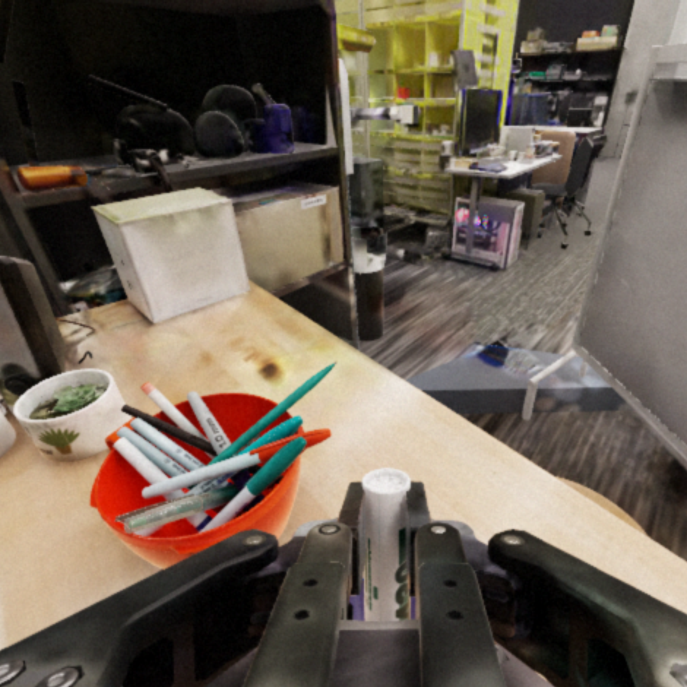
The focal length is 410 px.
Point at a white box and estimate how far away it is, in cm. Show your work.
Position in the image: (205, 266)
Edge pixels: (159, 194), (184, 313)
Span in the image = sqrt((184 - 159)^2 + (313 - 194)^2) = 122 px
Real span: about 18.8 cm
Distance = focal length * real span / span in the image = 410 * 18.8 / 122 = 63.2 cm
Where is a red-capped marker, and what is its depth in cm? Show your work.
Position in the image: (233, 467)
Edge pixels: (141, 495), (258, 456)
Span in the image = sqrt((258 - 141)^2 + (495 - 456)^2) = 123 px
Real span: about 8.6 cm
Distance = focal length * real span / span in the image = 410 * 8.6 / 123 = 28.7 cm
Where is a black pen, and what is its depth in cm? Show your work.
Position in the image: (187, 440)
Edge pixels: (122, 406), (214, 450)
Span in the image = sqrt((214 - 122)^2 + (450 - 406)^2) = 102 px
Real span: about 7.7 cm
Distance = focal length * real span / span in the image = 410 * 7.7 / 102 = 31.0 cm
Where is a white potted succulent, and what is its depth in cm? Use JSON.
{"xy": [91, 408], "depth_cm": 38.1}
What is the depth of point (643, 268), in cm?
143.8
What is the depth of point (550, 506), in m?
0.352
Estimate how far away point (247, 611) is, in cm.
9.7
